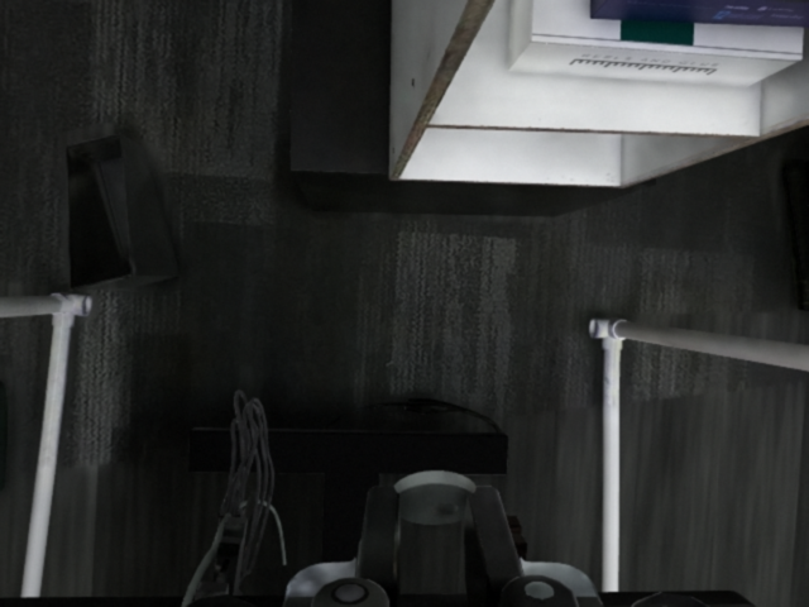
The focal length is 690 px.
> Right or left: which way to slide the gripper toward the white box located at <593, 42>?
right
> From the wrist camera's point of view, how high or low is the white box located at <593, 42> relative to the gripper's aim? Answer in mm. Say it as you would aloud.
up: one hundred seventy-one millimetres
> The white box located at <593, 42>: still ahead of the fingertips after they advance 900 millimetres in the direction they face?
no
